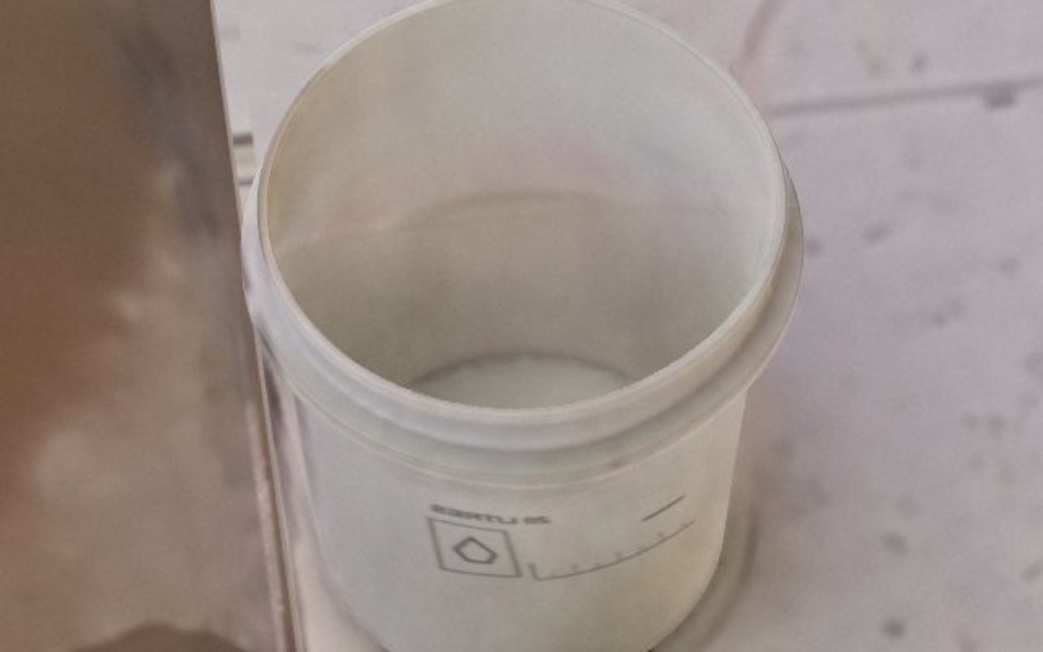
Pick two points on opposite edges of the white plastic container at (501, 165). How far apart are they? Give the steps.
Actual size ≈ 31.2 cm
Edge pixels: (253, 326), (788, 326)
Apparent size = 788 - 253 = 535 px
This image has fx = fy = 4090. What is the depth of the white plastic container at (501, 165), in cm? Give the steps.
Depth = focal length · actual size / apparent size = 4090 · 31.2 / 535 = 238.5 cm
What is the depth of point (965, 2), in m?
2.93
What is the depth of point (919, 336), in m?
2.76
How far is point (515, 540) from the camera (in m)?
2.42
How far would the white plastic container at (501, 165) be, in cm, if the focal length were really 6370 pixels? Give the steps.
Depth = focal length · actual size / apparent size = 6370 · 31.2 / 535 = 371.5 cm
